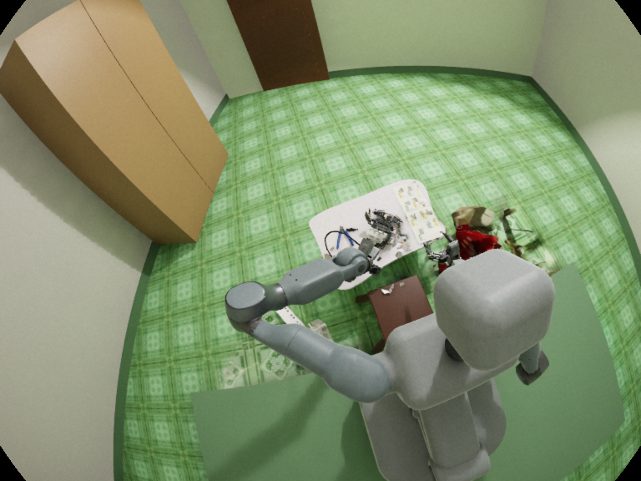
the open instruction booklet @ column 420, row 214 z-depth (metres) = 1.21
the point at column 258, row 298 z-depth (metres) = 0.60
the point at column 131, row 123 z-depth (metres) = 1.09
the point at column 208, row 337 z-depth (metres) = 1.41
the point at column 177, row 346 z-depth (metres) = 1.41
the point at column 606, row 267 z-depth (metres) = 1.01
